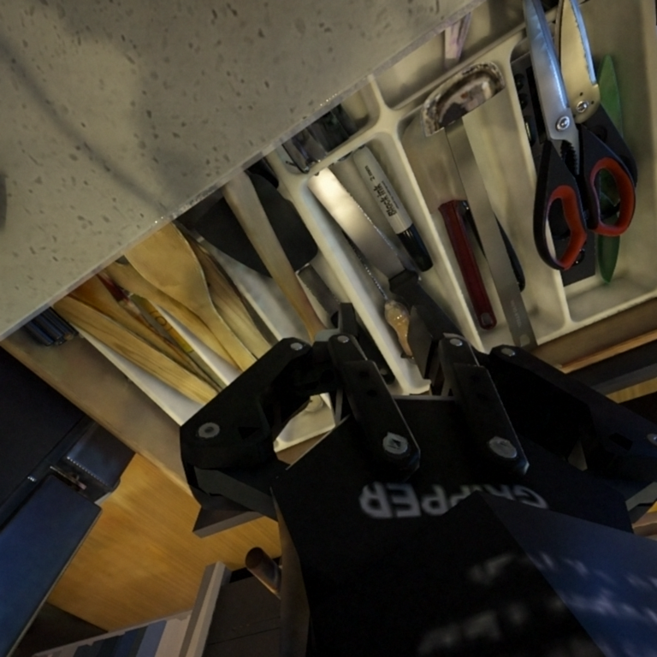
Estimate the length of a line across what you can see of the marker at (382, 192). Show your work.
Physical span ≈ 13.8 cm
Edges: (358, 149), (428, 270)
Span in pixels = √((428 - 358)² + (270 - 149)²) = 140 px
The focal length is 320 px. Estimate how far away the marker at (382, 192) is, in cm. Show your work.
Distance from the camera = focal length × physical span / span in pixels = 320 × 13.8 / 140 = 31.5 cm
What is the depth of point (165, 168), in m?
0.18
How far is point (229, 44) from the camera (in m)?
0.15
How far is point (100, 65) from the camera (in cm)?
15.6
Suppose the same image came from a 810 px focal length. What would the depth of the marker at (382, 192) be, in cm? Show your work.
Distance from the camera = focal length × physical span / span in pixels = 810 × 13.8 / 140 = 79.8 cm
